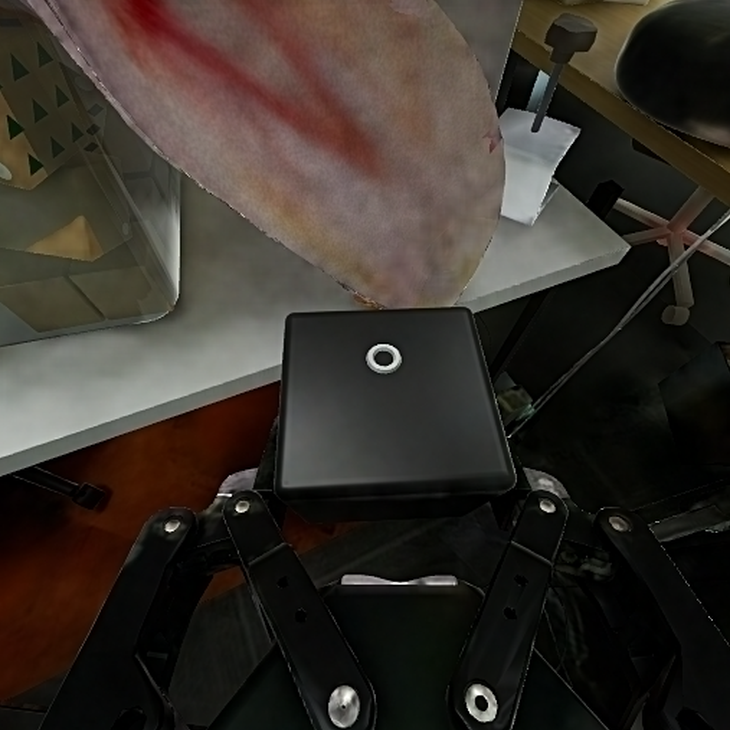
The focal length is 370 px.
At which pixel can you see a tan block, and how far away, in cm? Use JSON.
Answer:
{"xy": [64, 242], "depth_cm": 23.2}

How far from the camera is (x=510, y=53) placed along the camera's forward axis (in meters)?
0.971

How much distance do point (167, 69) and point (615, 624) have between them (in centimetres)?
24.7

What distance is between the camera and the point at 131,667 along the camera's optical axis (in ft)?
0.257

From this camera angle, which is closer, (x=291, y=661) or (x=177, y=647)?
(x=291, y=661)

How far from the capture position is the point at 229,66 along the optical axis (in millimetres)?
159

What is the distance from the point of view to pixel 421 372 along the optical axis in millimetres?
136

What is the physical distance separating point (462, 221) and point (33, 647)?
3.622 feet

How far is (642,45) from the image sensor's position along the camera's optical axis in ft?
1.056

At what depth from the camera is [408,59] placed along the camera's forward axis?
0.185 meters

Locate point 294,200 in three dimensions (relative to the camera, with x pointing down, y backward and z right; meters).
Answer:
(-0.089, -0.203, -0.038)

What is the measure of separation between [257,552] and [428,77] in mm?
228

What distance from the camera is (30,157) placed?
0.188m

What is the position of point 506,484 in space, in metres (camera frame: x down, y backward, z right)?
(0.037, -0.116, 0.044)

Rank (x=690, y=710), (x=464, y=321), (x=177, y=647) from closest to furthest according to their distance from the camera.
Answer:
(x=690, y=710), (x=177, y=647), (x=464, y=321)

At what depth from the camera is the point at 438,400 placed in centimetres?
12.9

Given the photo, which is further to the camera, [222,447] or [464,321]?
[222,447]

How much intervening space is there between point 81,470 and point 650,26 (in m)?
1.259
